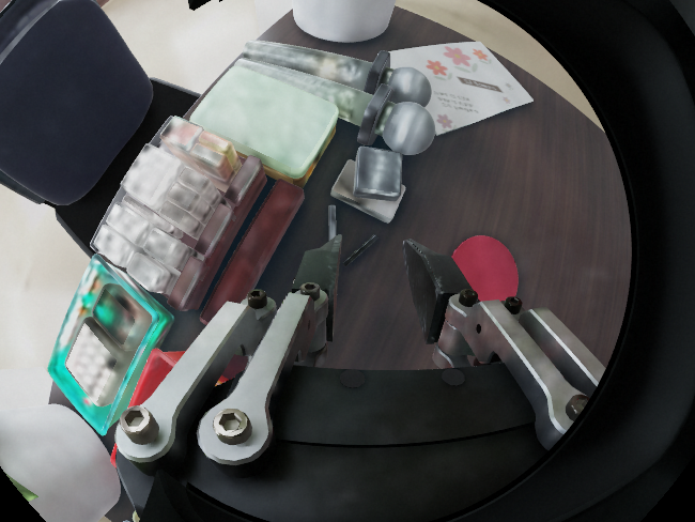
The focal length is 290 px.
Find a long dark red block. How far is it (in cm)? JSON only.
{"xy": [252, 249], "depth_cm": 23.6}
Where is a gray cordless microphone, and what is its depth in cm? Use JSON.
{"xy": [411, 137], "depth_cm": 25.5}
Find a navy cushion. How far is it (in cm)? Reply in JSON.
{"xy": [64, 88], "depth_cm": 30.3}
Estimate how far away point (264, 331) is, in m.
0.067
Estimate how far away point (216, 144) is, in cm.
21.0
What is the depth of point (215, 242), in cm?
22.3
